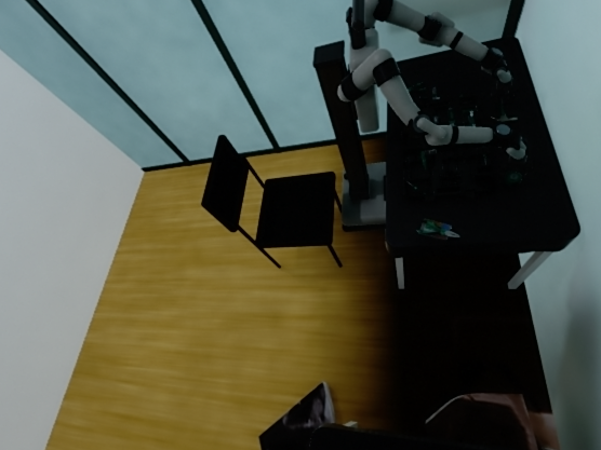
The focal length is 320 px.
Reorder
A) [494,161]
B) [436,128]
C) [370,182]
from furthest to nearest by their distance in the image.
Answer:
[370,182], [494,161], [436,128]

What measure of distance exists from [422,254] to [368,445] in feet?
2.53

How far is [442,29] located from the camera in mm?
1327

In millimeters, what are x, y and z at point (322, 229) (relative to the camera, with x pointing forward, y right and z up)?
(1804, 124, -25)

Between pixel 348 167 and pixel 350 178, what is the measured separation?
4.32 inches

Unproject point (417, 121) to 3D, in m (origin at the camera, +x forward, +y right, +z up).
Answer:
(1.144, 0.417, 0.369)

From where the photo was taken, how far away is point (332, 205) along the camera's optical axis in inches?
73.64

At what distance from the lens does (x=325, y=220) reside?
1824 millimetres

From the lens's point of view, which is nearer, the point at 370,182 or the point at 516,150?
the point at 516,150

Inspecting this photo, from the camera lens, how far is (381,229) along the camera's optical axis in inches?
84.10

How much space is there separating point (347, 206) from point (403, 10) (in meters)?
1.13

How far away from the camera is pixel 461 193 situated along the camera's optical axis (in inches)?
53.10

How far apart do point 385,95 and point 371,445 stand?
48.75 inches

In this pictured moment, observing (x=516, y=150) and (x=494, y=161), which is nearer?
(x=516, y=150)

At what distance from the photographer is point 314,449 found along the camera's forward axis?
1106mm

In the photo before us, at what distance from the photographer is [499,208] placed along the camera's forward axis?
51.14 inches

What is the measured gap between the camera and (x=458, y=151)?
144.2 centimetres
